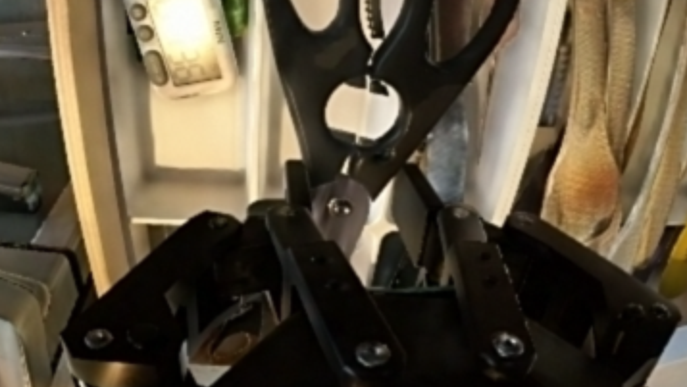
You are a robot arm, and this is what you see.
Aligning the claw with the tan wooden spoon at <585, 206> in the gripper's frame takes 22 cm right and 8 cm down.
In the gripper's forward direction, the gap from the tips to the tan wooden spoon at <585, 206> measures 12 cm.
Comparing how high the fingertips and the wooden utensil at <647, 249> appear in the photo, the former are higher.
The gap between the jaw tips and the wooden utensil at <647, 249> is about 37 cm.
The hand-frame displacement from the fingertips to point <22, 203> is 24 cm left, 9 cm down and 16 cm forward.
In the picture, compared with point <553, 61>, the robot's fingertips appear lower.
